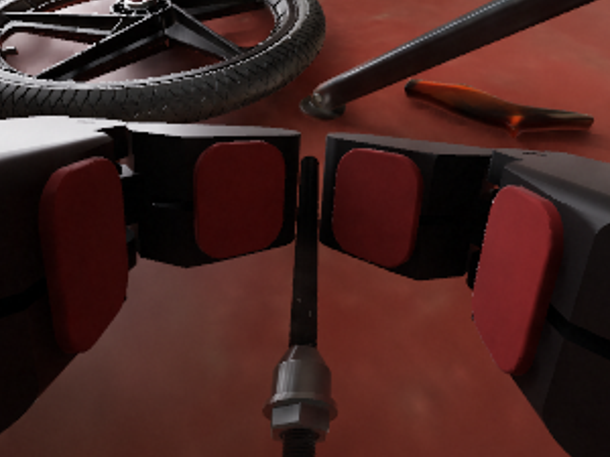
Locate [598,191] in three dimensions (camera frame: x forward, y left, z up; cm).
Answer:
(6.0, -4.7, 0.6)

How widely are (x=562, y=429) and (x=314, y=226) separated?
100 mm

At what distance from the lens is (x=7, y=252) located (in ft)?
0.19

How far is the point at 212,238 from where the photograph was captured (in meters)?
0.12

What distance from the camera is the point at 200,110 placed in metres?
0.40

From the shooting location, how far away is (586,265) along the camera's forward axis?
56mm

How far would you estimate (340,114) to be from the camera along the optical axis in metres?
0.44

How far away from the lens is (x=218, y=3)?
1.953ft

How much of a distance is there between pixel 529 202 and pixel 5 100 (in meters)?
0.47

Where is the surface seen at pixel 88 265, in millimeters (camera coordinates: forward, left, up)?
(74, 39, -6)

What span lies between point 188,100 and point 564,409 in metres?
0.40

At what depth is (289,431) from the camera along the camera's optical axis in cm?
9.9

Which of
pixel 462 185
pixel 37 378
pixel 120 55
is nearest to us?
pixel 37 378

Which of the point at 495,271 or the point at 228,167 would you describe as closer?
the point at 495,271

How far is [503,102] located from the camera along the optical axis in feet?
1.42

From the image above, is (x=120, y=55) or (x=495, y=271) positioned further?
(x=120, y=55)

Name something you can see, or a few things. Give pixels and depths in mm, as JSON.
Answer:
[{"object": "dark axle rod", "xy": [308, 411], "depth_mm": 98}]
